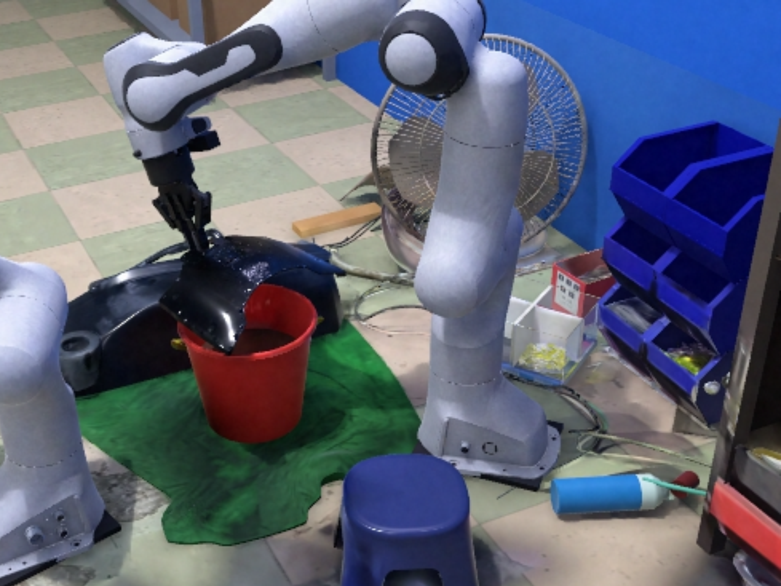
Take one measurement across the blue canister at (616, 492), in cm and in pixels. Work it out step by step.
True size: about 20.1 cm
Edges: (551, 497), (694, 488)
Size in pixels = sqrt((694 - 551)^2 + (497 - 488)^2) = 143 px
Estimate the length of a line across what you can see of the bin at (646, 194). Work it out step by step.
True size: about 21.9 cm
Edges: (631, 219), (723, 124)
Size in pixels = sqrt((723 - 631)^2 + (219 - 124)^2) = 132 px
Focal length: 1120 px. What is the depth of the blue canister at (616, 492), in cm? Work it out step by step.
Distance = focal length * true size / size in pixels = 1120 * 20.1 / 143 = 157.4 cm
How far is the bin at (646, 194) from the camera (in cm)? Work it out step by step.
Distance = focal length * true size / size in pixels = 1120 * 21.9 / 132 = 185.8 cm
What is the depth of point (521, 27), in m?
2.34
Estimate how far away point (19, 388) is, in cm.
140.9
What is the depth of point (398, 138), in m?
2.17
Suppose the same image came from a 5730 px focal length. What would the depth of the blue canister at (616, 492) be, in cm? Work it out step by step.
Distance = focal length * true size / size in pixels = 5730 * 20.1 / 143 = 805.4 cm
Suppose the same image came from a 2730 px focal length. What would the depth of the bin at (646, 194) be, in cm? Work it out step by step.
Distance = focal length * true size / size in pixels = 2730 * 21.9 / 132 = 452.9 cm
